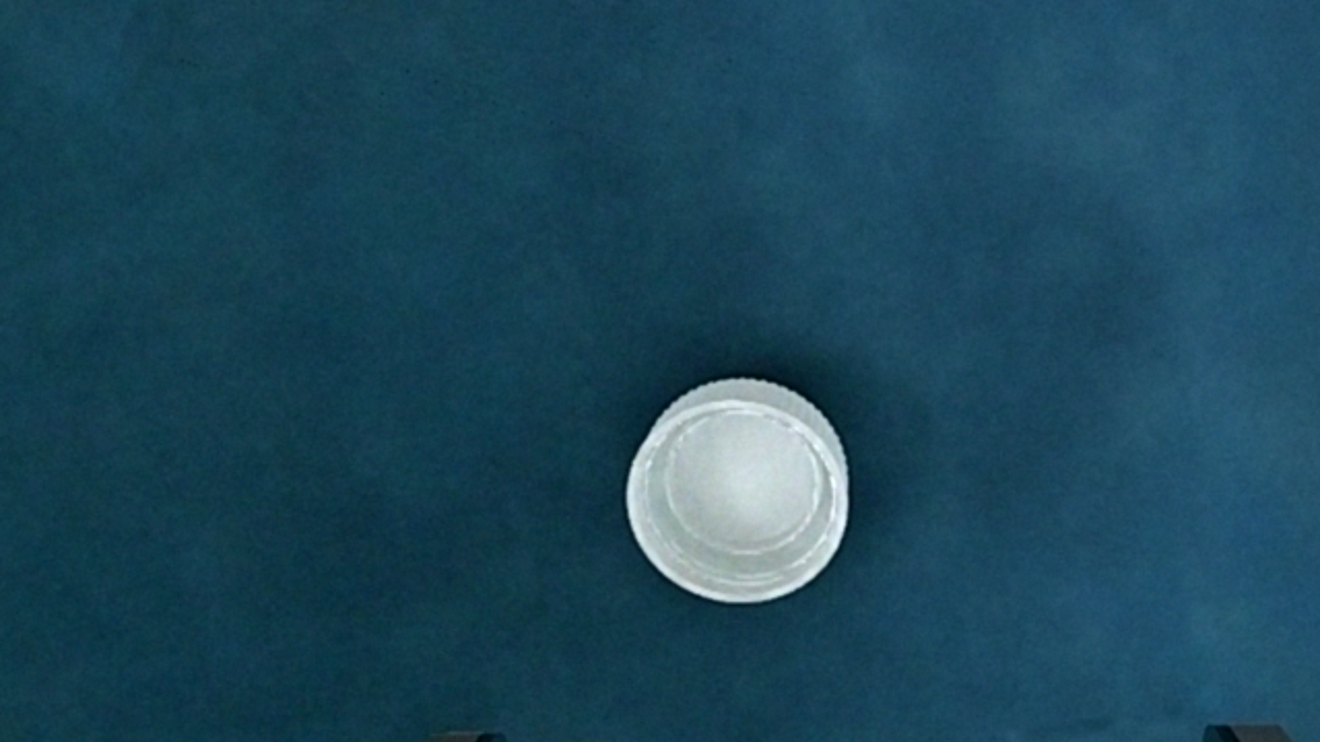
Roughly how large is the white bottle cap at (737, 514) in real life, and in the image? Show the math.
Actual size ~ 3.1 cm
Edge pixels: (737, 379), (737, 601)
Size in pixels = 601 - 379 = 222 px
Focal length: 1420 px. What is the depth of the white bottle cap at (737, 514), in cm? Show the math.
Depth = focal length * actual size / size in pixels = 1420 * 3.1 / 222 = 19.8 cm
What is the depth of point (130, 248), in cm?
19.6
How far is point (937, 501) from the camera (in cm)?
20.2
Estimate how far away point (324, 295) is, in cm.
19.6
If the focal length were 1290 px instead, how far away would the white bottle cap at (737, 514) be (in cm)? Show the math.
Depth = focal length * actual size / size in pixels = 1290 * 3.1 / 222 = 18.0 cm
